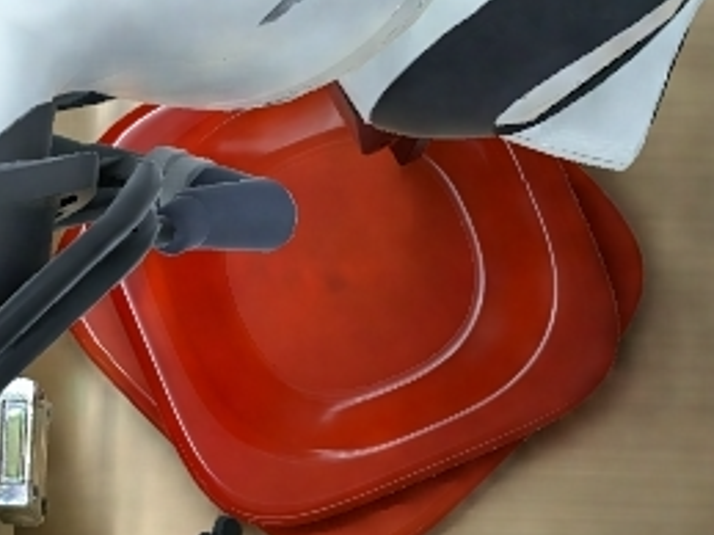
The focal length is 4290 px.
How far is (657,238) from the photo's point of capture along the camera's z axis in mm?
1402

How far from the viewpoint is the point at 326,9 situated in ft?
2.649

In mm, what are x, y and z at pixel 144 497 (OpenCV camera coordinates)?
(-69, 75, 1390)

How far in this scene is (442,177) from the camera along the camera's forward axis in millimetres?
1404

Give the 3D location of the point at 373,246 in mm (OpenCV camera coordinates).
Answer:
(5, -7, 1400)

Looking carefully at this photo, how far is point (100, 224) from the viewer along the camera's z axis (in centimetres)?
74.1

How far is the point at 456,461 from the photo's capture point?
1.371m

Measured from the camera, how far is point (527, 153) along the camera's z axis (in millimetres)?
1389

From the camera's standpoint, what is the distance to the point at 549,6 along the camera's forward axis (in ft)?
3.501

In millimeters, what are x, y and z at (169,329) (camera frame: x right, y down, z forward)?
(-60, 20, 1381)

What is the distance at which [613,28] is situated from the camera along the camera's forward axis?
3.544 ft

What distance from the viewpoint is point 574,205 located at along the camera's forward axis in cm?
138.7

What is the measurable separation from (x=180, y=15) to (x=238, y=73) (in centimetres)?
4.8
